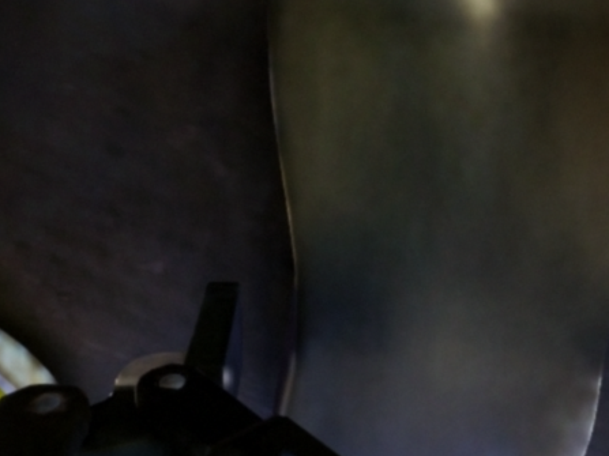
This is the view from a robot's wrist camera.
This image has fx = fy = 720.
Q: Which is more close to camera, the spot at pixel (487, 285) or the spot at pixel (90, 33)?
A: The spot at pixel (487, 285)
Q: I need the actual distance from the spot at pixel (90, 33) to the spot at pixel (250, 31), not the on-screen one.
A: 0.036 m
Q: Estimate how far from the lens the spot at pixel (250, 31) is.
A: 0.162 m
